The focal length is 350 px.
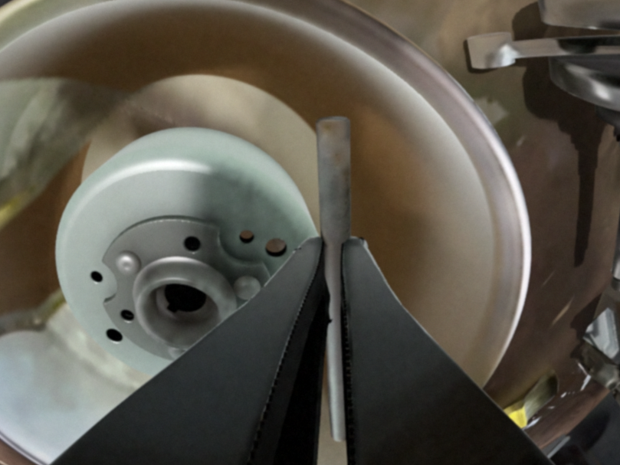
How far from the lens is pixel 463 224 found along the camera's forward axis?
4.17 inches

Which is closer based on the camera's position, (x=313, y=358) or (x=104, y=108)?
(x=313, y=358)

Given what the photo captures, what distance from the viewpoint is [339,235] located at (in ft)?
0.255

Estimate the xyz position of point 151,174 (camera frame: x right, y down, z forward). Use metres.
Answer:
(-0.048, -0.016, 0.098)

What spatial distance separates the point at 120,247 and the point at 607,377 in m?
0.372

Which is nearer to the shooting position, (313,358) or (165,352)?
(313,358)

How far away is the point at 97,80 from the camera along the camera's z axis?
0.359ft

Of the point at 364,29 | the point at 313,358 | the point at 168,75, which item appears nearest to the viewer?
the point at 364,29

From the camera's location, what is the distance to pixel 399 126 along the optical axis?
0.117 m

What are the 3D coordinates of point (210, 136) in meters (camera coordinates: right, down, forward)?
(-0.036, -0.033, 0.118)

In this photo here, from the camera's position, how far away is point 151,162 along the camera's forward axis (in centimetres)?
9.7

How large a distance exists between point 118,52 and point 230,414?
0.125 meters

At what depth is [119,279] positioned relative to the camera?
0.109 metres

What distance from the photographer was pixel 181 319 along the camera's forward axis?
125mm

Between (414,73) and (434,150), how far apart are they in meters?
0.052

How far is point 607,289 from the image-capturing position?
243 mm

